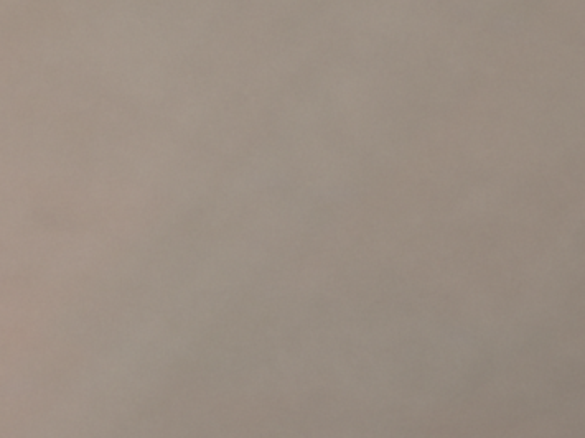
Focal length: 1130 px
which farther the spot at pixel <511, 346> vs the spot at pixel <14, 9>: The spot at pixel <511, 346>
the spot at pixel <45, 155> or the spot at pixel <341, 269> in front: The spot at pixel <45, 155>
Euclidean the spot at pixel <341, 358>–the spot at pixel <511, 346>: 11 cm
the spot at pixel <341, 358> depth (from camera): 65 cm
range to the spot at pixel <355, 205>: 53 cm
the spot at pixel <510, 130> depth estimate: 51 cm
